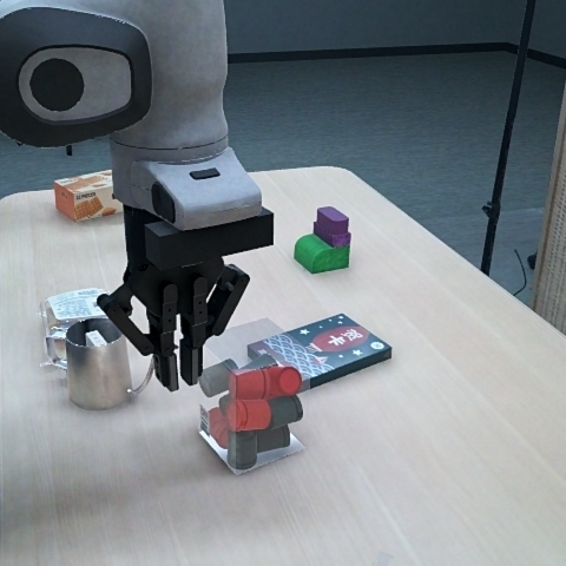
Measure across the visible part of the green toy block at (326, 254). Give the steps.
Real size ≈ 8.6 cm
Edges: (293, 254), (348, 254)
Size in the image = 348 - 293 = 55 px
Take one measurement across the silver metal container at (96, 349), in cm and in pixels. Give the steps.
Real size ≈ 10.1 cm
Edges: (82, 320), (123, 402)
Size in the image = √((123 - 82)² + (402 - 320)²) = 92 px
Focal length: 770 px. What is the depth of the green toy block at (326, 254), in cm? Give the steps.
Depth = focal length · real size / size in the image = 770 · 8.6 / 55 = 120.4 cm
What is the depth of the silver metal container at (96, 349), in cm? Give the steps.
Depth = focal length · real size / size in the image = 770 · 10.1 / 92 = 84.5 cm
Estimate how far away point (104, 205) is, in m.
1.339
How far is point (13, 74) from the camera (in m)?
0.463
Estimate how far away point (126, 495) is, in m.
0.715
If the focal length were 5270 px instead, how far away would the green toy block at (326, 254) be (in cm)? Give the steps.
Depth = focal length · real size / size in the image = 5270 · 8.6 / 55 = 824.0 cm
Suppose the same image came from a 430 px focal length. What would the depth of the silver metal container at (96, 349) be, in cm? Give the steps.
Depth = focal length · real size / size in the image = 430 · 10.1 / 92 = 47.2 cm
